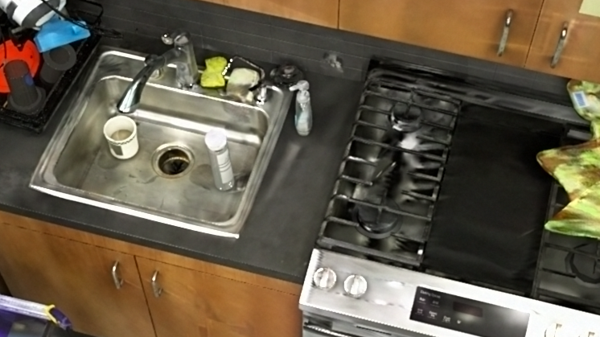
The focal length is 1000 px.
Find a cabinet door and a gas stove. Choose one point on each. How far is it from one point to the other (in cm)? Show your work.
Cabinet door: pixel (259, 324), depth ≈ 271.6 cm
Gas stove: pixel (416, 262), depth ≈ 228.0 cm
Difference in the image plane ≈ 41.2 cm
Depth difference = 271.6 − 228.0 = 43.6 cm
Distance = √(difference in the image plane² + depth difference²) = √(41.2² + 43.6²) = 60.0 cm
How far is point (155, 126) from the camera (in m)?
2.744
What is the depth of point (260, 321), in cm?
269.7
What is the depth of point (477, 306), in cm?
225.0
